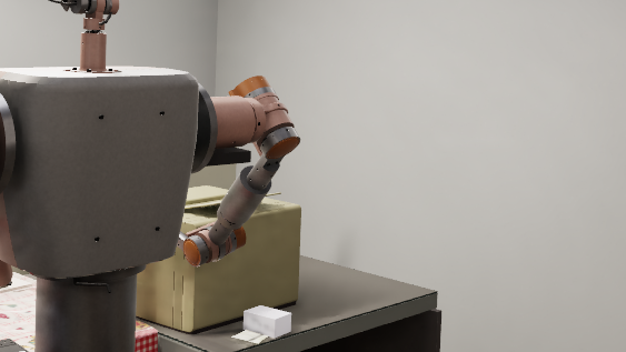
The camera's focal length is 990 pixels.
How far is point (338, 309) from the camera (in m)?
2.465
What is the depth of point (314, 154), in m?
3.985
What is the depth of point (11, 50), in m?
3.650
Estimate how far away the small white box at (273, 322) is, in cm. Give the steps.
Physical size ≈ 11.2 cm
Edges: (243, 315), (291, 327)
Size in the image = sqrt((291 - 243)^2 + (327 - 315)^2) = 49 px
Distance = focal length * physical size / size in the image = 990 * 11.2 / 49 = 226.3 cm
